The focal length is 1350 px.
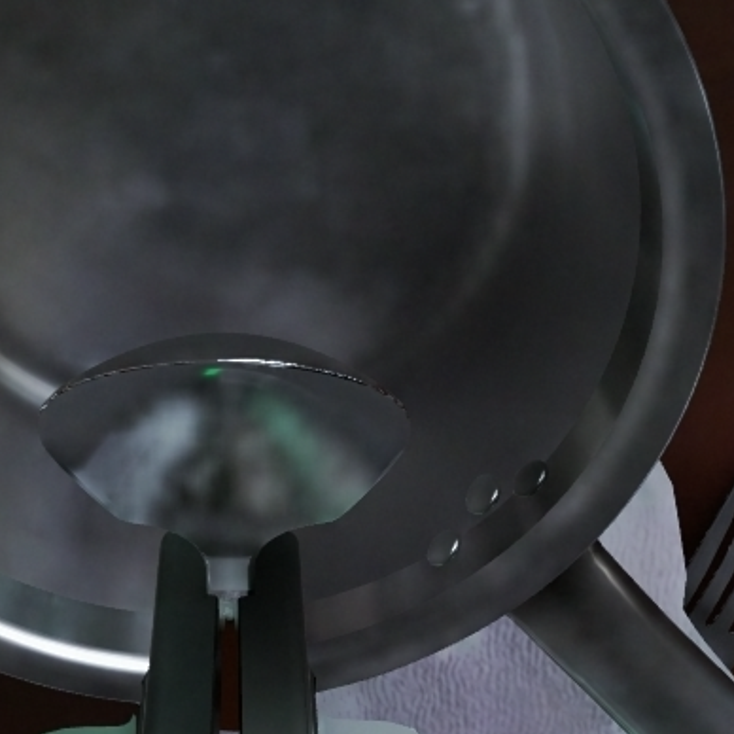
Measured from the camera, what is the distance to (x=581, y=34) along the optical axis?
0.712ft

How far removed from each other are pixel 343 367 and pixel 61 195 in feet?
0.604

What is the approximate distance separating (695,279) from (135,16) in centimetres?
11.7

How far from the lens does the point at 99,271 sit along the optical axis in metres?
0.277

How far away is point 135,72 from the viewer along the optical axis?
258 millimetres

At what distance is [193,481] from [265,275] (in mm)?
159

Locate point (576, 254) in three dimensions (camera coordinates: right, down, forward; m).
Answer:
(0.037, -0.020, 0.248)

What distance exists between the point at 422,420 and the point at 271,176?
5.8 cm

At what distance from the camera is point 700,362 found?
0.209 metres

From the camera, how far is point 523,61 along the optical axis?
0.261 metres

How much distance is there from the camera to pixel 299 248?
27.9 centimetres

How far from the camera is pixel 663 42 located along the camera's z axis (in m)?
0.184

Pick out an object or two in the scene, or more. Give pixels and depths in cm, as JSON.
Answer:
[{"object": "fork", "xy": [719, 634], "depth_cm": 32.5}, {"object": "teaspoon", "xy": [216, 413], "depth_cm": 12.1}]

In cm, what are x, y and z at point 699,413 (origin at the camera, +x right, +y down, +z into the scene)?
(7.4, 1.1, 31.1)

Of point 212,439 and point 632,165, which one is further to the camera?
point 632,165

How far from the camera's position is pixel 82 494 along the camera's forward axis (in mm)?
269
